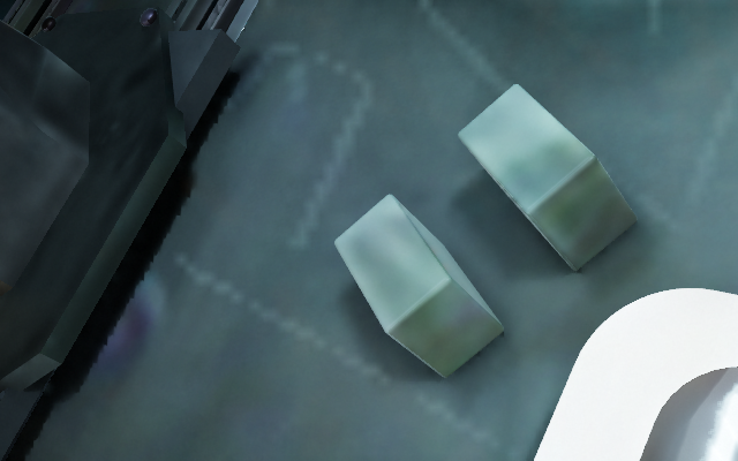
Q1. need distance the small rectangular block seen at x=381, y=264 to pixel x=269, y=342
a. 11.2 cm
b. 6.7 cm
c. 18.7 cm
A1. b. 6.7 cm

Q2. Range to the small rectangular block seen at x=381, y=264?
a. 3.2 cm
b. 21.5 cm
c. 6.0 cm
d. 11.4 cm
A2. b. 21.5 cm

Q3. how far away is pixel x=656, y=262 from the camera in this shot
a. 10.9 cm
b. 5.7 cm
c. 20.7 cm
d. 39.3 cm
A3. c. 20.7 cm

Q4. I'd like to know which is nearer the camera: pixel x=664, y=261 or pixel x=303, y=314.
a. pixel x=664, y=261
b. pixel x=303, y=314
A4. a. pixel x=664, y=261

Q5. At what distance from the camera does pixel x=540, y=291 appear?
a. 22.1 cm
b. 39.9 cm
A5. a. 22.1 cm

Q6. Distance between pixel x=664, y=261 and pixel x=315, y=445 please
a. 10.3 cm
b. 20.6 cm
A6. a. 10.3 cm

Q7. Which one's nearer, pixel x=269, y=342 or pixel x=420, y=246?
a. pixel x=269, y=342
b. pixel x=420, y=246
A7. b. pixel x=420, y=246

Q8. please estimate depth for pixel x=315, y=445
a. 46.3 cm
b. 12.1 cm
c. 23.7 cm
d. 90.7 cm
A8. c. 23.7 cm

